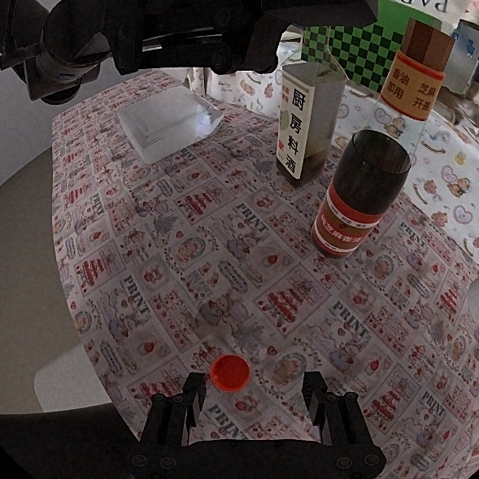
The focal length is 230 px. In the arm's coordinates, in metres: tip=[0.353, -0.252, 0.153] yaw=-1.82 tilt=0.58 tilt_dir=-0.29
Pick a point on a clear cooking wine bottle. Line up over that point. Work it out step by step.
Clear cooking wine bottle: at (306, 96)
Spot straight below the gripper: (250, 372)
Offset right in the image ≈ 0.056 m
Offset up in the image ≈ 0.245 m
Image right, in the arm's axes = (cos(yaw), sin(yaw)) = (cos(-1.82), sin(-1.82)) = (-0.247, -0.969)
Image up, in the arm's axes = (-sin(yaw), cos(yaw)) = (0.969, -0.247)
Move = offset right · image right + offset up · image up = 0.056 · (-0.247, -0.969) + 0.245 · (0.969, -0.247) = (0.224, -0.115) m
Target = tip + move = (0.353, -0.252) + (0.224, -0.115) = (0.577, -0.367) m
Distance to move = √(0.224² + (-0.115)²) = 0.252 m
Lined up to begin with (within 0.02 m)? 0.252 ≥ 0.02, so no
